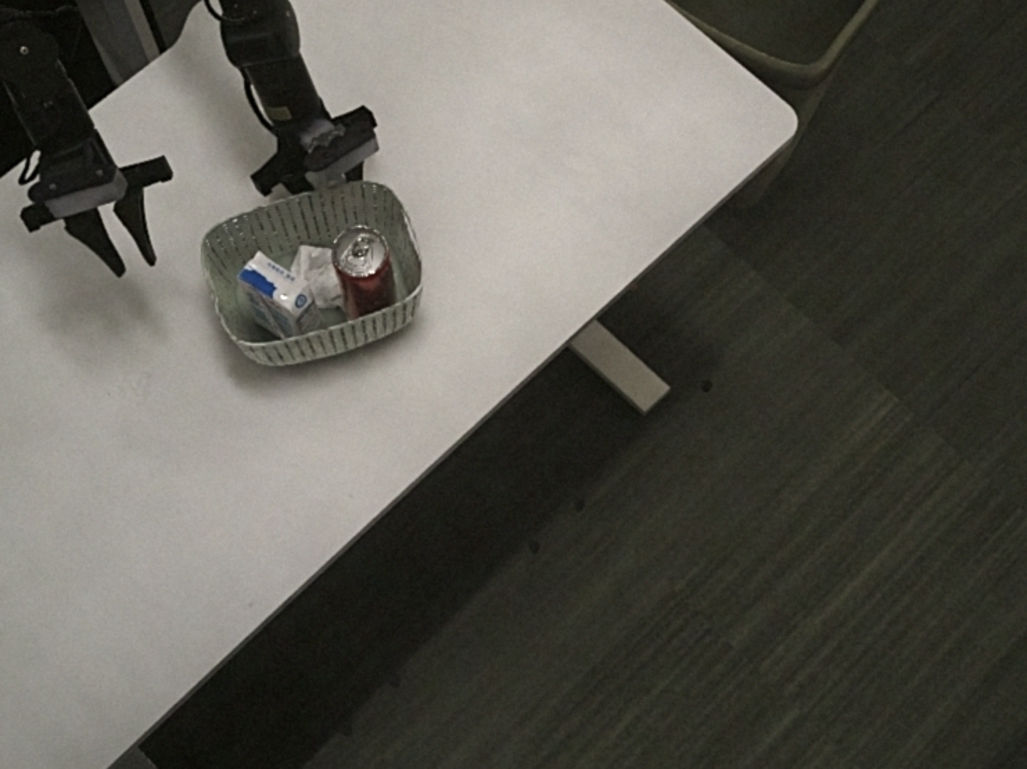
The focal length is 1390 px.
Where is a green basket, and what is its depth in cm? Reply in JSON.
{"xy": [262, 340], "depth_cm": 148.0}
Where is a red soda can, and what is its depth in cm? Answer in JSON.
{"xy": [376, 286], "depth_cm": 137.4}
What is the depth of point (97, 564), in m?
1.398
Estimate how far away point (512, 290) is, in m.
1.516
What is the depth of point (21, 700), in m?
1.352
